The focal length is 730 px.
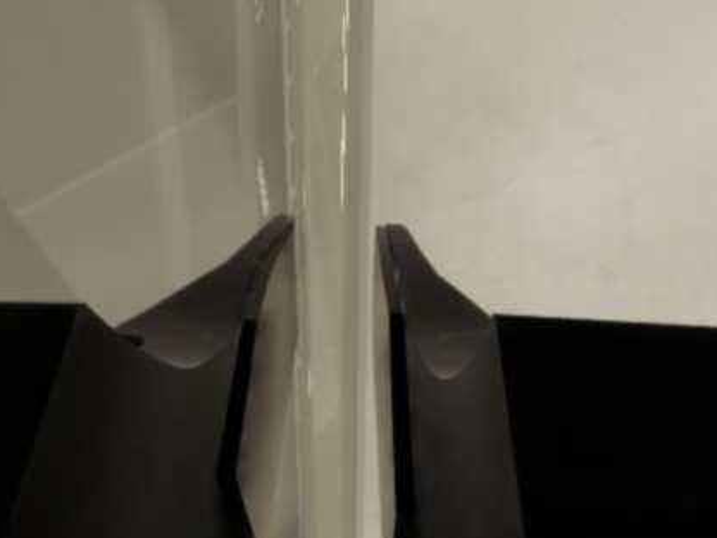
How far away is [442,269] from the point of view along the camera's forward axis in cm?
23.0

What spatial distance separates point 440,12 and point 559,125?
0.151 feet

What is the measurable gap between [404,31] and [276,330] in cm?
11.7

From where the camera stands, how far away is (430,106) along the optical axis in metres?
0.208

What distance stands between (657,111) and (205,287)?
0.153 meters

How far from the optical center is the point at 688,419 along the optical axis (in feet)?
0.110

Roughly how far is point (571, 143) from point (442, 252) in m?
0.050

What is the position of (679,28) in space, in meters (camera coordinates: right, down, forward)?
(0.085, -0.063, 0.194)

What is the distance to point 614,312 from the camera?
23.3 centimetres

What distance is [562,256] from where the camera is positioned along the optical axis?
0.225m

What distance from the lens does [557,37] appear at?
19.7 cm

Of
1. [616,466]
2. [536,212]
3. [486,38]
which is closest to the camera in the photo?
[616,466]

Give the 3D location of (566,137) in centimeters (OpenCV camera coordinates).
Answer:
(5.9, -3.8, 20.9)

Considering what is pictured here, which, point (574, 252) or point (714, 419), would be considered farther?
point (574, 252)

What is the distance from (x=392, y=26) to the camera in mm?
199

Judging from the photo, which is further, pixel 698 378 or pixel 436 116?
pixel 436 116

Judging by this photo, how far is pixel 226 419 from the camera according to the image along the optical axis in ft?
0.272

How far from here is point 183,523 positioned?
0.065 meters

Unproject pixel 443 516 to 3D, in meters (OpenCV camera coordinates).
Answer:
(0.007, 0.021, 0.062)

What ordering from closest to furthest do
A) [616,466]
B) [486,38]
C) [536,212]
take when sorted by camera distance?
[616,466], [486,38], [536,212]

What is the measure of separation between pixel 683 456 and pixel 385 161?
0.615ft

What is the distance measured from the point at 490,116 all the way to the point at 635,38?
0.042 metres

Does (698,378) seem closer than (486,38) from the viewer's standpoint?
Yes
